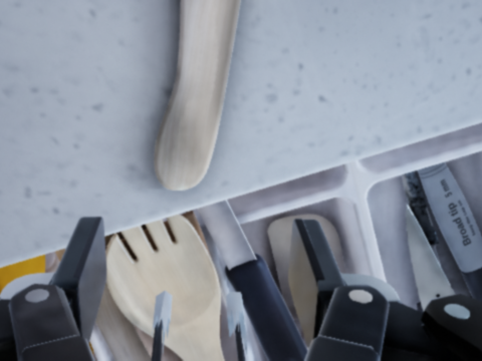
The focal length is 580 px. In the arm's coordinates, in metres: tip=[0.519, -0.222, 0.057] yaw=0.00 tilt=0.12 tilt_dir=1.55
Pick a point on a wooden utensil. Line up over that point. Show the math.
Wooden utensil: at (186, 167)
Going straight down, the gripper lands at: (198, 184)
Gap right in the picture ≈ -0.005 m
Gap up in the picture ≈ 0.009 m
Picture right, in the arm's axes = (cos(yaw), sin(yaw)) = (cos(0.00), sin(0.00)) = (1.000, 0.000)
Picture up, in the arm's axes = (-sin(yaw), cos(yaw)) = (0.000, 1.000)
Move = gap right × picture right + gap up × picture up = -0.005 × (1.000, 0.000) + 0.009 × (0.000, 1.000) = (-0.005, 0.009) m
Goal = tip + move = (0.519, -0.222) + (-0.005, 0.009) = (0.514, -0.213) m
Distance to move = √((-0.005)² + 0.009²) = 0.010 m
Lined up to begin with (within 0.02 m)? 0.010 < 0.02, so yes
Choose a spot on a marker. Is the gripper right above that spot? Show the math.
Marker: at (468, 260)
Going straight down, the gripper lands at: (198, 184)
Gap right in the picture ≈ 0.181 m
Gap up in the picture ≈ -0.093 m
Picture right, in the arm's axes = (cos(yaw), sin(yaw)) = (cos(0.00), sin(0.00)) = (1.000, 0.000)
Picture up, in the arm's axes = (-sin(yaw), cos(yaw)) = (0.000, 1.000)
Move = gap right × picture right + gap up × picture up = 0.181 × (1.000, 0.000) + (-0.093) × (0.000, 1.000) = (0.181, -0.093) m
Goal = tip + move = (0.519, -0.222) + (0.181, -0.093) = (0.700, -0.315) m
Distance to move = √(0.181² + (-0.093)²) = 0.203 m
Lined up (within 0.02 m)? 0.203 ≥ 0.02, so no
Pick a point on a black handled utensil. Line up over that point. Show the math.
Black handled utensil: at (250, 281)
Going straight down, the gripper lands at: (198, 184)
Gap right in the picture ≈ 0.032 m
Gap up in the picture ≈ -0.093 m
Picture right, in the arm's axes = (cos(yaw), sin(yaw)) = (cos(0.00), sin(0.00)) = (1.000, 0.000)
Picture up, in the arm's axes = (-sin(yaw), cos(yaw)) = (0.000, 1.000)
Move = gap right × picture right + gap up × picture up = 0.032 × (1.000, 0.000) + (-0.093) × (0.000, 1.000) = (0.032, -0.093) m
Goal = tip + move = (0.519, -0.222) + (0.032, -0.093) = (0.551, -0.315) m
Distance to move = √(0.032² + (-0.093)²) = 0.098 m
Lined up to begin with (within 0.02 m)? 0.098 ≥ 0.02, so no
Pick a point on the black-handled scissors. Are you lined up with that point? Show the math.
Black-handled scissors: at (427, 276)
Going straight down, the gripper lands at: (198, 184)
Gap right in the picture ≈ 0.154 m
Gap up in the picture ≈ -0.104 m
Picture right, in the arm's axes = (cos(yaw), sin(yaw)) = (cos(0.00), sin(0.00)) = (1.000, 0.000)
Picture up, in the arm's axes = (-sin(yaw), cos(yaw)) = (0.000, 1.000)
Move = gap right × picture right + gap up × picture up = 0.154 × (1.000, 0.000) + (-0.104) × (0.000, 1.000) = (0.154, -0.104) m
Goal = tip + move = (0.519, -0.222) + (0.154, -0.104) = (0.673, -0.326) m
Distance to move = √(0.154² + (-0.104)²) = 0.186 m
Lined up (within 0.02 m)? 0.186 ≥ 0.02, so no
